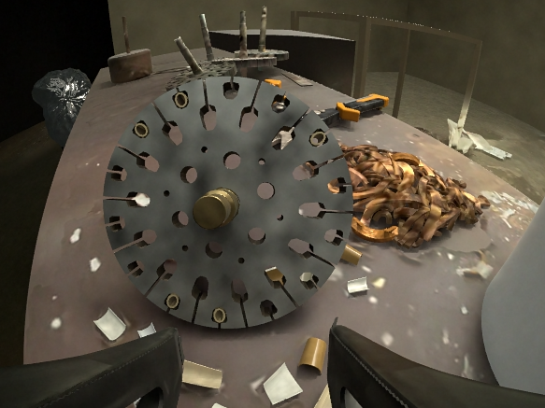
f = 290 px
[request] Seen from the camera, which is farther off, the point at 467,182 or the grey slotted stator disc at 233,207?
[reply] the point at 467,182
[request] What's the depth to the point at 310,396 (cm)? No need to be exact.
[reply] approximately 11 centimetres
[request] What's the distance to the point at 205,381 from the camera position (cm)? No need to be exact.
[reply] approximately 12 centimetres
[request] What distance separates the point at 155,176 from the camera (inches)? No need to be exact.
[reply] approximately 5 inches
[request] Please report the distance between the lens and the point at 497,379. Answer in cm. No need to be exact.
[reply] approximately 10 centimetres
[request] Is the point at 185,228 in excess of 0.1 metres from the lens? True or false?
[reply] true
